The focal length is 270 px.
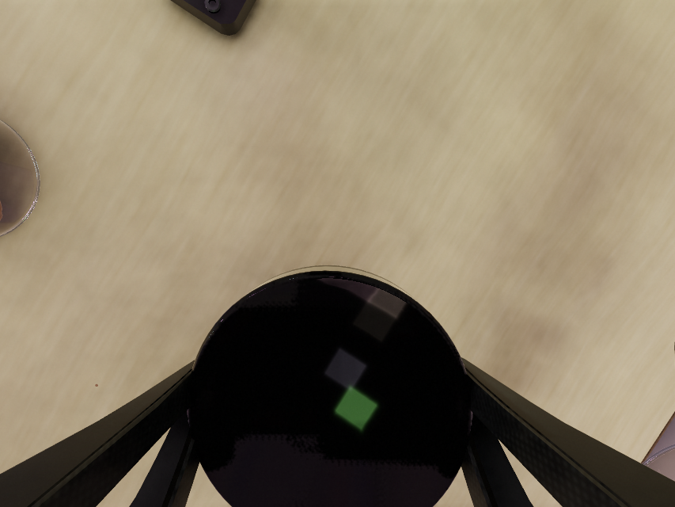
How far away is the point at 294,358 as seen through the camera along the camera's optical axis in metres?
0.076

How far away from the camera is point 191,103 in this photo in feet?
0.591

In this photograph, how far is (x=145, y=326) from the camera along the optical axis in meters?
0.189

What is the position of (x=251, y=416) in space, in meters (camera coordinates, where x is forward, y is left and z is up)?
(0.077, 0.025, -0.047)

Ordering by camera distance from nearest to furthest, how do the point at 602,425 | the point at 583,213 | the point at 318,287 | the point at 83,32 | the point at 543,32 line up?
the point at 318,287
the point at 83,32
the point at 543,32
the point at 583,213
the point at 602,425

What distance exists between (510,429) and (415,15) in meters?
0.254

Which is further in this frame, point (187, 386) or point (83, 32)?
point (83, 32)

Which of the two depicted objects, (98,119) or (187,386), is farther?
(98,119)

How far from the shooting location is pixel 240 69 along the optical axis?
18.4 centimetres

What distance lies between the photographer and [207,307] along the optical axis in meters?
0.195

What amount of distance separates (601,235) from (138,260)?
373 mm

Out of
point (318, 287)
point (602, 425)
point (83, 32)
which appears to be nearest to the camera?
point (318, 287)

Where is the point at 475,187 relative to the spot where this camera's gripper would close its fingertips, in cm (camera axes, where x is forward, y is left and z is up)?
(13.1, -11.3, 9.4)

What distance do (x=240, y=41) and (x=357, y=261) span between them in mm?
173

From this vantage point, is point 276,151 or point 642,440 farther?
point 642,440

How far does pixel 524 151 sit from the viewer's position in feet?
0.747

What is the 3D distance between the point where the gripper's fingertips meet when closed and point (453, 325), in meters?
0.173

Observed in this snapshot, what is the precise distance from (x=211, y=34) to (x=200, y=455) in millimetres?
234

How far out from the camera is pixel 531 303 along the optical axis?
0.243 m

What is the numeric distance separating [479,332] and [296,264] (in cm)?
16.5

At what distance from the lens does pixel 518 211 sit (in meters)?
0.232

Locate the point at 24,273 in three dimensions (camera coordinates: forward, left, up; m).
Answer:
(0.172, 0.212, -0.014)

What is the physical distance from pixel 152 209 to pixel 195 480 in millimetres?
210

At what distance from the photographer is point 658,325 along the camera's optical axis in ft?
0.886

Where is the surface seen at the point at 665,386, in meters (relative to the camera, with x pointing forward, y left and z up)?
(0.279, -0.313, -0.128)

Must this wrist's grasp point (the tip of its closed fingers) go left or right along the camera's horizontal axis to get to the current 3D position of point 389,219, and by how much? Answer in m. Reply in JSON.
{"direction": "right", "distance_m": 0.043}

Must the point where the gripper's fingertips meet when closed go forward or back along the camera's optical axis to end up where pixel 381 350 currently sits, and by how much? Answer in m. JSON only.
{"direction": "back", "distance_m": 0.017}
